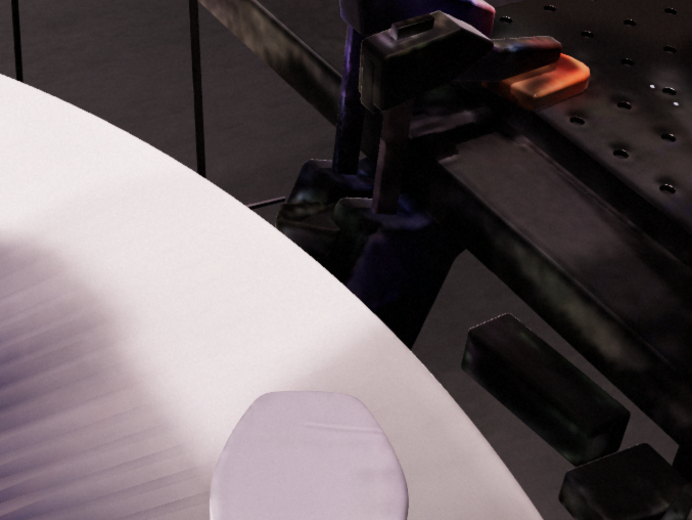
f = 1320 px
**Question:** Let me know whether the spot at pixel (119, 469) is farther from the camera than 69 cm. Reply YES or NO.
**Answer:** NO

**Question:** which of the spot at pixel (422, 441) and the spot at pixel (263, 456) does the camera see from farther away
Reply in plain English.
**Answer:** Given the spot at pixel (422, 441) and the spot at pixel (263, 456), the farther one from the lens is the spot at pixel (422, 441).

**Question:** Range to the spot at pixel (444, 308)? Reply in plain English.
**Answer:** In camera coordinates, the spot at pixel (444, 308) has a depth of 207.2 cm.

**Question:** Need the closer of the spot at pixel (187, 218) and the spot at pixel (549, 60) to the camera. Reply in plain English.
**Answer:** Comparing the spot at pixel (187, 218) with the spot at pixel (549, 60), the nearer to the camera is the spot at pixel (187, 218).

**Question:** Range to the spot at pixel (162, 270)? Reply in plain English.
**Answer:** The camera is separated from the spot at pixel (162, 270) by 43.3 cm.

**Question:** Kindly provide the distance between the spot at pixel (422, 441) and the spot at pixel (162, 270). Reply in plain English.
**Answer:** The straight-line distance between the spot at pixel (422, 441) and the spot at pixel (162, 270) is 11.0 cm.

